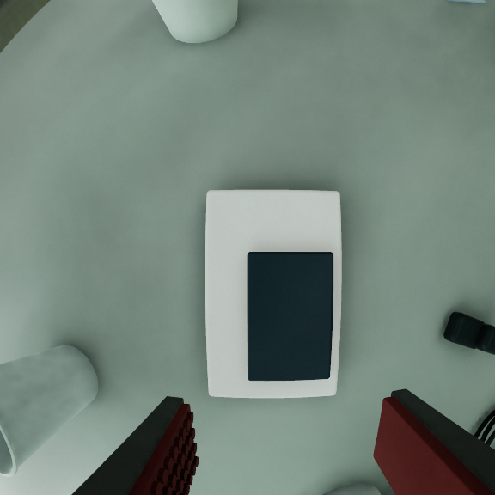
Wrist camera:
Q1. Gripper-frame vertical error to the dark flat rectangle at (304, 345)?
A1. Up by 8 mm.

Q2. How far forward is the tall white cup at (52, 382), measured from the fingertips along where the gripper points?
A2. Around 48 mm.

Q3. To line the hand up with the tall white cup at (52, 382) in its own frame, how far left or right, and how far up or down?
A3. Left by 121 mm; down by 20 mm.

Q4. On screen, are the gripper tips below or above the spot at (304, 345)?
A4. Below.

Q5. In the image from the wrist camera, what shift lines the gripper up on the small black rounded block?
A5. Right by 122 mm; up by 3 mm.

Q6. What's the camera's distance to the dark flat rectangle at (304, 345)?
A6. Around 124 mm.

